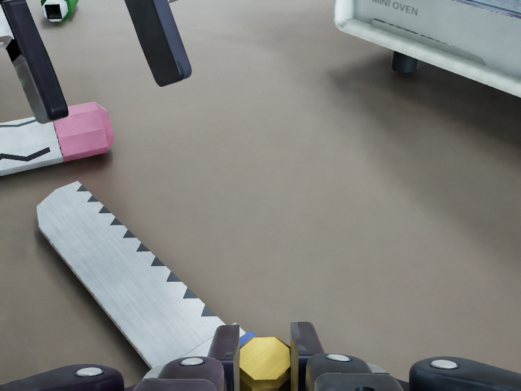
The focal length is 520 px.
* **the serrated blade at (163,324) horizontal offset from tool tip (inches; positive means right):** -1.4
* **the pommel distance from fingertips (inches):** 7.7
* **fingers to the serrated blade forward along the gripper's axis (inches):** 1.9
